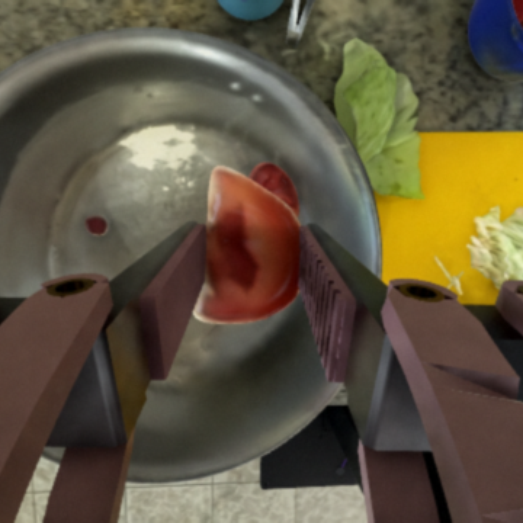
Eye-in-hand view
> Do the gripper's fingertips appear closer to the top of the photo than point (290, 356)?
yes
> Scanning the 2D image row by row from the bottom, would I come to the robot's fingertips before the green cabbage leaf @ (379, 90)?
yes
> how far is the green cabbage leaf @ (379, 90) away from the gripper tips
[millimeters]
199 mm
